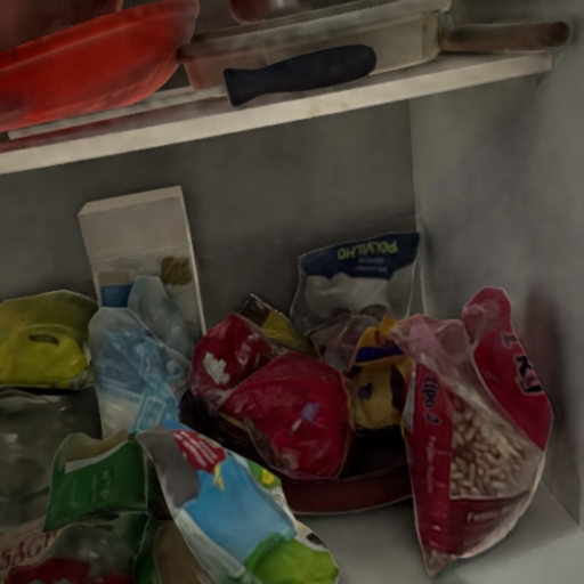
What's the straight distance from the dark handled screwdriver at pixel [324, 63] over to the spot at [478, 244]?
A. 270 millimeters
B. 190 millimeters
A. 270 millimeters
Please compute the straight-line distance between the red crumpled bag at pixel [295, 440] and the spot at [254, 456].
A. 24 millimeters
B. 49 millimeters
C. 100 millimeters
C. 100 millimeters
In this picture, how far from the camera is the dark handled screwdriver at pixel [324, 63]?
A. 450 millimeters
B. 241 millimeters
A. 450 millimeters
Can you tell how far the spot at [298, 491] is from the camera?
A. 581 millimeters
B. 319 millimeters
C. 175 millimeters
A. 581 millimeters
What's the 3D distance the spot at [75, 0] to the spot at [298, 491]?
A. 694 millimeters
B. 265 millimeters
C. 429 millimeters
C. 429 millimeters
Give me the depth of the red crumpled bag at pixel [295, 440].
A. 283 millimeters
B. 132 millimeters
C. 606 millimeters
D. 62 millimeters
C. 606 millimeters
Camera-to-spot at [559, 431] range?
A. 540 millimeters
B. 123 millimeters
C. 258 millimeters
A. 540 millimeters
